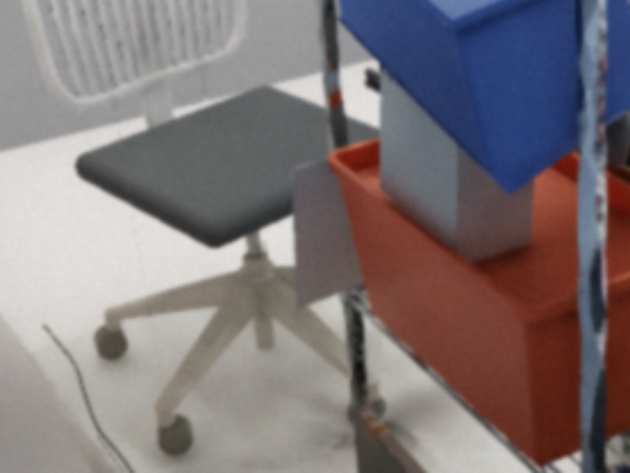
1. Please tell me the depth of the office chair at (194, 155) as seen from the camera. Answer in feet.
About 8.8 ft
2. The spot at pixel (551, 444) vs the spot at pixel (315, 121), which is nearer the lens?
The spot at pixel (551, 444)
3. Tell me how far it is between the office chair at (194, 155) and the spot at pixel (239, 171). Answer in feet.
About 0.4 ft
